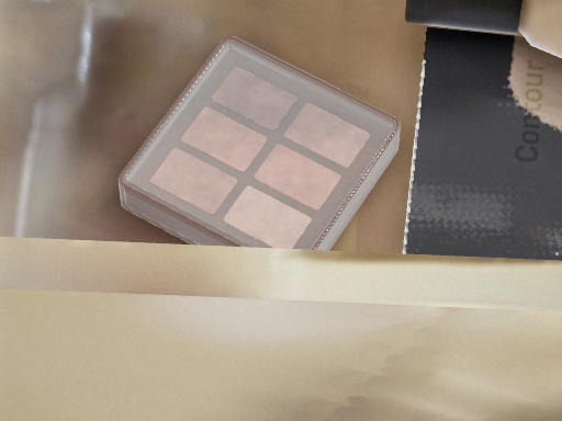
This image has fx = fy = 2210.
Input: Report the point-to-point distance between the spot at x=134, y=419 and the grey-brown eyeshadow palette @ x=300, y=137. Tell me briefly.
Output: I get 92 mm.
Input: how far is it the spot at x=144, y=251 to the spot at x=515, y=327
Tell me briefly.
Output: 86 mm or so.
Input: Can you tell me which is farther away, the spot at x=531, y=150 or the spot at x=144, y=251? Tell me briefly.
Output: I think the spot at x=531, y=150.
Input: The spot at x=19, y=261 and the spot at x=215, y=14: distance? Tell me briefly.
Output: Approximately 157 mm.
Input: From the camera, how far is the grey-brown eyeshadow palette @ x=300, y=137? Tell me briefly.
Output: About 600 mm.
Input: The spot at x=19, y=261 is how far from the camera? Tell me briefly.
Output: It's about 502 mm away.
